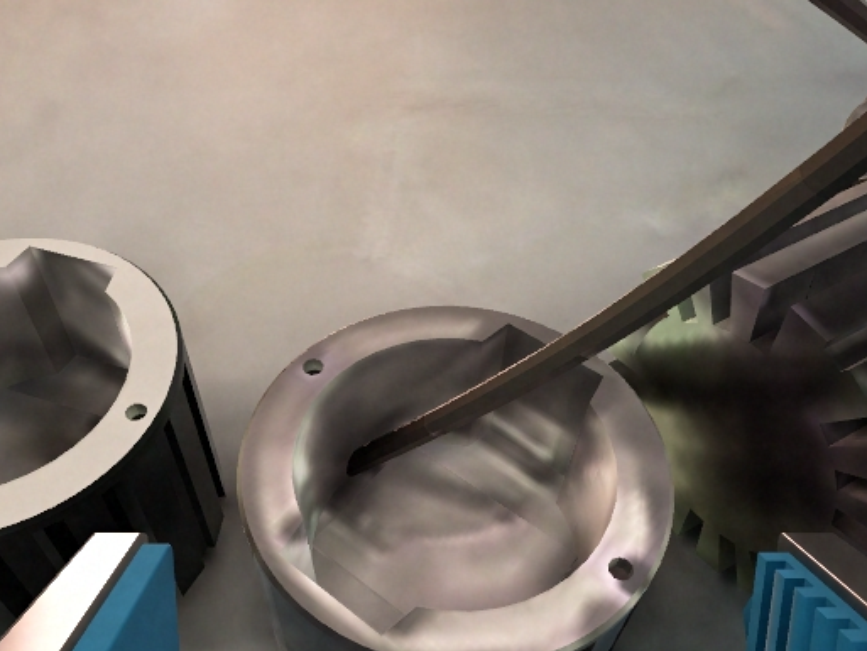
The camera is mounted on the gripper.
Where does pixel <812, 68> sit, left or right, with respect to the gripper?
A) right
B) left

A) right

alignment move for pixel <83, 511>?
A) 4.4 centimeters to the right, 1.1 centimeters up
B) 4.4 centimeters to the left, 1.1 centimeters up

B) 4.4 centimeters to the left, 1.1 centimeters up

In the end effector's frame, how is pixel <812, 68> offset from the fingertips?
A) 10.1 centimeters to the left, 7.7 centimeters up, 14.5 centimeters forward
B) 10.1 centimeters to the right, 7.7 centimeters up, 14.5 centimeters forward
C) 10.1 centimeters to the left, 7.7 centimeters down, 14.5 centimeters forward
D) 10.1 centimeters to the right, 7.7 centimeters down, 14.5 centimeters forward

B) 10.1 centimeters to the right, 7.7 centimeters up, 14.5 centimeters forward

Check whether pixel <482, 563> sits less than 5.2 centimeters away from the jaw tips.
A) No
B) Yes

B) Yes

